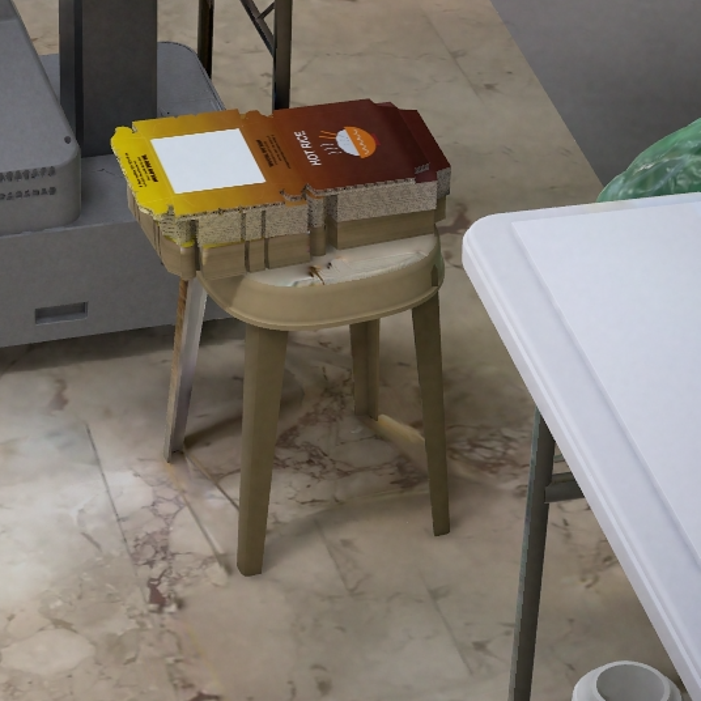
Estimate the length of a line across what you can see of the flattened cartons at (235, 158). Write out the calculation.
Real size: about 38.2 cm
Edges: (125, 172), (413, 136)
Apparent size = sqrt((413 - 125)^2 + (172 - 136)^2) = 290 px
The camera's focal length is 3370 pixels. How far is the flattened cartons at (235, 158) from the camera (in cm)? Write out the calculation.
Distance from the camera = focal length * real size / apparent size = 3370 * 38.2 / 290 = 443.9 cm
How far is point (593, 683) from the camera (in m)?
3.570
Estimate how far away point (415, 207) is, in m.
4.324
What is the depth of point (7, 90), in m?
4.724
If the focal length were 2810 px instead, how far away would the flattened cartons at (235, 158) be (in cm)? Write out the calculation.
Distance from the camera = focal length * real size / apparent size = 2810 * 38.2 / 290 = 370.1 cm
